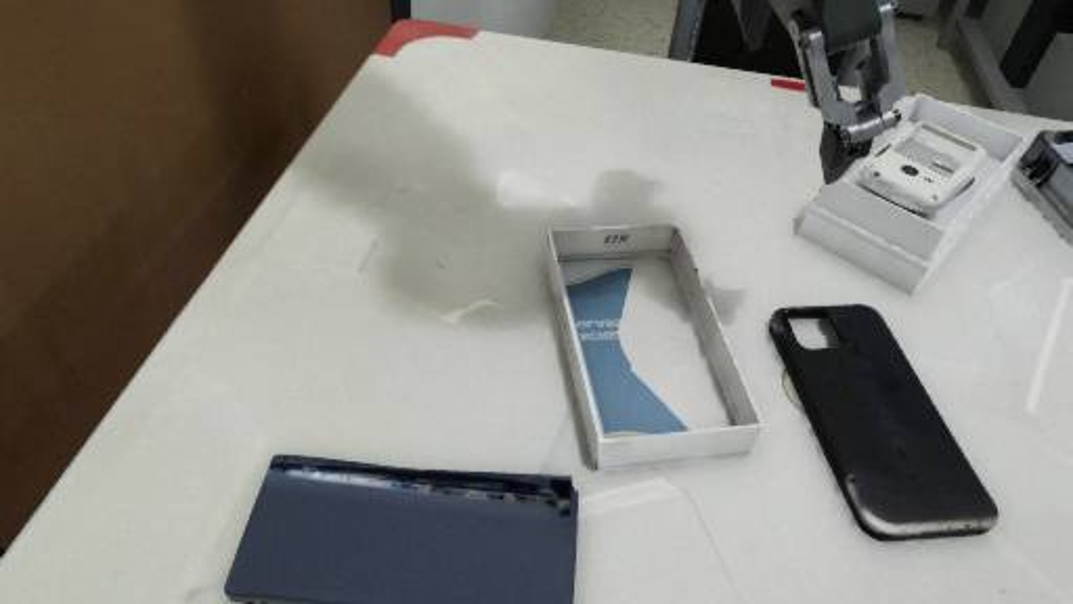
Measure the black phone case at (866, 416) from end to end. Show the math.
True size ≈ 16.2 cm
Opposite edges: (800, 306), (941, 538)
Size in pixels = √((941 - 800)² + (538 - 306)²) = 271 px
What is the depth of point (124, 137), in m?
0.65
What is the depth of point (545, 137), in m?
0.63
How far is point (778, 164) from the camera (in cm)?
62.4
